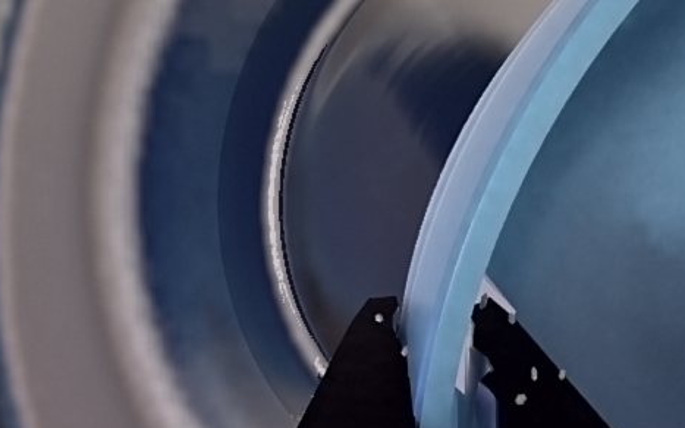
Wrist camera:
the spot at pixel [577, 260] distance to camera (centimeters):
12.4
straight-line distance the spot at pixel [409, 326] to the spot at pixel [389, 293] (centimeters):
11.6
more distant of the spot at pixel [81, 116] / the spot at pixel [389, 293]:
spot at pixel [389, 293]
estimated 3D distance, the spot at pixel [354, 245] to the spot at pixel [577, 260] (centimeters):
7.3
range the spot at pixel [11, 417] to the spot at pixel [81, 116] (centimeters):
6.1
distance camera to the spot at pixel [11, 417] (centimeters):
11.5
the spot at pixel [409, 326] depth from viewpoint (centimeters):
7.8
